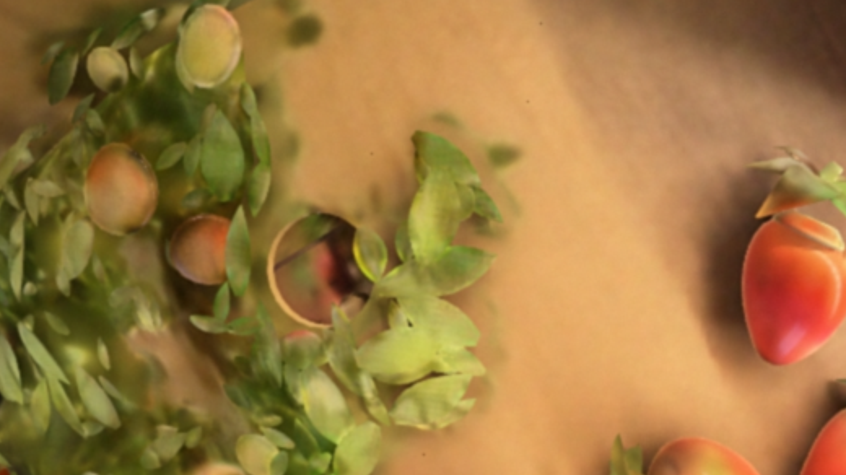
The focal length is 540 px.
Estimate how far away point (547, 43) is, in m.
0.099
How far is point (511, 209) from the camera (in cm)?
9.9
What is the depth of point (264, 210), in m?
0.099
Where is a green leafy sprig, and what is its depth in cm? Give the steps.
Location: (446, 183)
Edges: (394, 297), (472, 165)
Size in the image = √((472 − 394)² + (297 − 165)²) = 153 px
True size ≈ 2.7 cm
Depth = focal length × true size ÷ size in the image = 540 × 2.7 ÷ 153 = 9.5 cm
